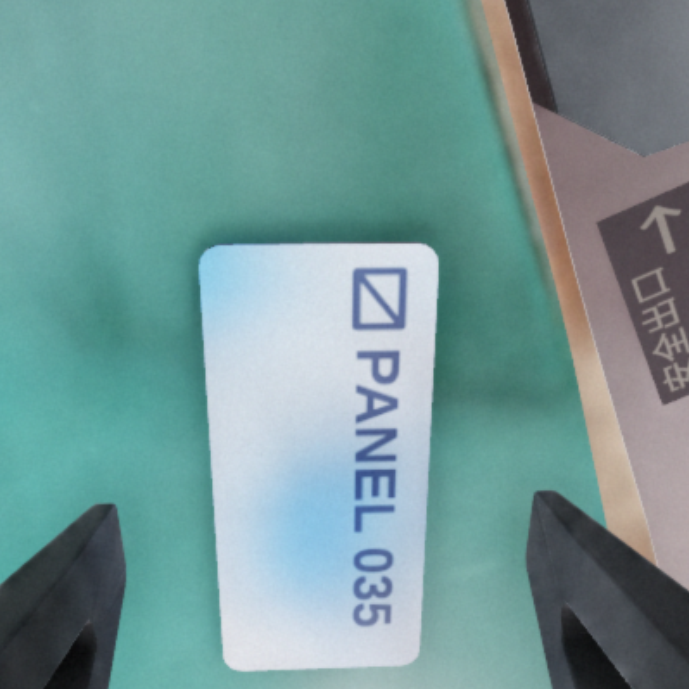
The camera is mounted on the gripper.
<question>How far from the camera would you say the white-blue panel at (297, 422) is in mm?</question>
<answer>121 mm</answer>
<question>The surface at (82, 380) closer than 70 mm to the lens? Answer yes or no.</question>
<answer>no</answer>
<question>Does the surface at (128, 672) sit beyond the 60 mm mark from the camera? Answer yes or no.</question>
<answer>yes</answer>
